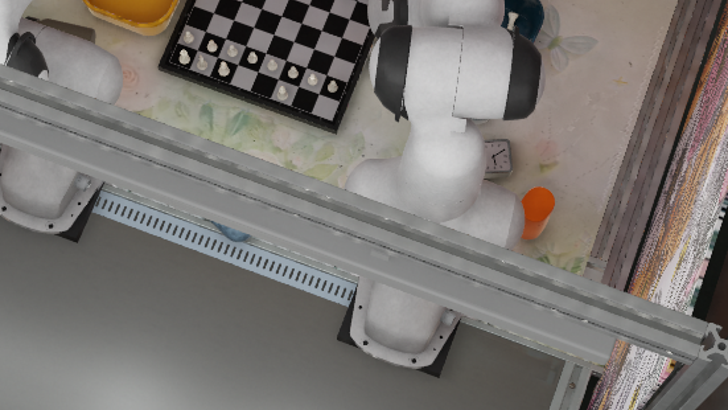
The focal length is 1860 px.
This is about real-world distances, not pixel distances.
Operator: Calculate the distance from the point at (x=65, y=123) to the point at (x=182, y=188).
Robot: Around 14 cm, point to point.
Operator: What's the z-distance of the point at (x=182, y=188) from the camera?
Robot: The camera is 200 cm from the point at (x=182, y=188).
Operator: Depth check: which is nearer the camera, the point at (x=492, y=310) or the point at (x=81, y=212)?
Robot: It's the point at (x=492, y=310).
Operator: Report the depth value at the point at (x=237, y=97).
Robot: Maybe 303 cm.
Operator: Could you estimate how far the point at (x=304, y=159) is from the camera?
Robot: Approximately 301 cm.
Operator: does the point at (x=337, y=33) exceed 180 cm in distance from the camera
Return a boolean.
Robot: True
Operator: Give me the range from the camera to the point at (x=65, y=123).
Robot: Depth: 196 cm.
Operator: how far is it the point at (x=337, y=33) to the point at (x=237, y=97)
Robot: Approximately 20 cm.
